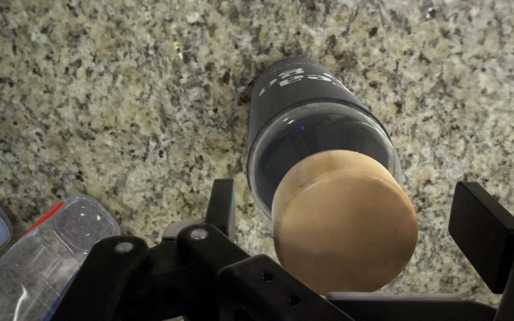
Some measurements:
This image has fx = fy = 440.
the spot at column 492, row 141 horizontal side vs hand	right
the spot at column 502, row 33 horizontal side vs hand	right
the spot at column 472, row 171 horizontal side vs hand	right
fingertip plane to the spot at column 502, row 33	20.7 centimeters
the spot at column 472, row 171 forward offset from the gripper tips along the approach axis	20.3 centimeters
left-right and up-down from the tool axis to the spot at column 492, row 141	right by 17.0 centimeters and down by 5.0 centimeters
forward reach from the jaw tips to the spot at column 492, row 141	20.4 centimeters
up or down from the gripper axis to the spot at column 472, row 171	down
